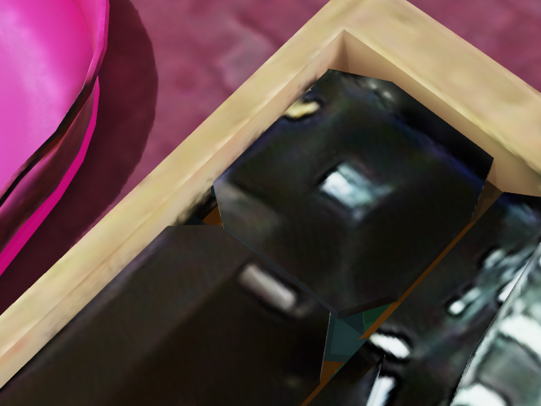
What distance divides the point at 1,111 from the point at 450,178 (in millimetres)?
100

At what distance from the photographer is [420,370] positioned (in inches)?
6.94

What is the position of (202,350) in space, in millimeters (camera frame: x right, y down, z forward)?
(-11, 24, 179)

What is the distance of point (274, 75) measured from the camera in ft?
0.651

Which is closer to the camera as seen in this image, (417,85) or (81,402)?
(81,402)

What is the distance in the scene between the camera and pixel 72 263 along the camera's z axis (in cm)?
18.3

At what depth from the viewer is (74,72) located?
242mm

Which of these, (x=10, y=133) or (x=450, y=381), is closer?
(x=450, y=381)

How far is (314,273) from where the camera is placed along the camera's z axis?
185 millimetres

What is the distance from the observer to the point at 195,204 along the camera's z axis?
19.8cm

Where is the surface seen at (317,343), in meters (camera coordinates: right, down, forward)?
(0.008, 0.023, 0.179)

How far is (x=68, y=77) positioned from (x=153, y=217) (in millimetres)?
65

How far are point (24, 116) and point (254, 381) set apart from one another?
9.0 centimetres

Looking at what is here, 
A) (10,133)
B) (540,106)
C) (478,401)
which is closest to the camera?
(478,401)

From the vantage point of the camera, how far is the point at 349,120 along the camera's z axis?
0.199 m

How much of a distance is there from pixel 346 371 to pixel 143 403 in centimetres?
3.2

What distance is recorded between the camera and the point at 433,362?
0.580ft
